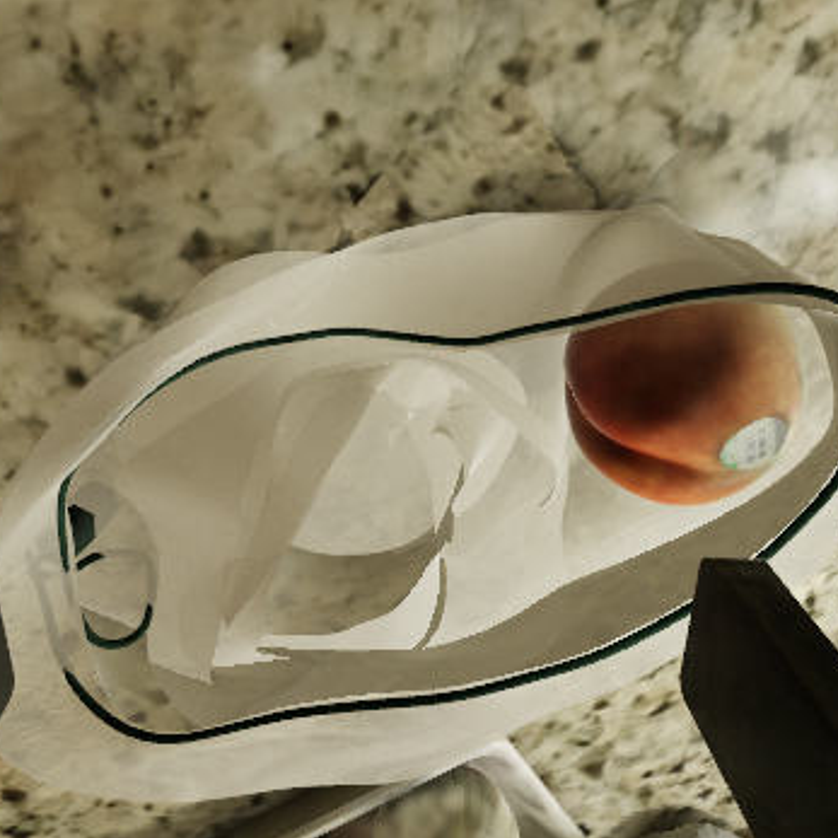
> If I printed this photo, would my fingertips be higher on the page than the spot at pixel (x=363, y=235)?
No.
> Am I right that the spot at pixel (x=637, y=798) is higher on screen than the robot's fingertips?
No.
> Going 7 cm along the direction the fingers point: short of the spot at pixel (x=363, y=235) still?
Yes.
